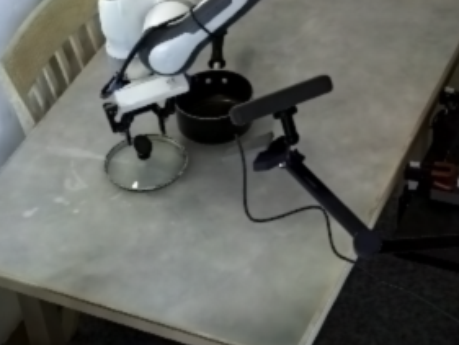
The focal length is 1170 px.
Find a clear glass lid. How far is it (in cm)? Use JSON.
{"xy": [160, 167], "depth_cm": 232.7}
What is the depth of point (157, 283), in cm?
213.8
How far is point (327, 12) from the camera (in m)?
2.647
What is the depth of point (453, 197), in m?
2.182
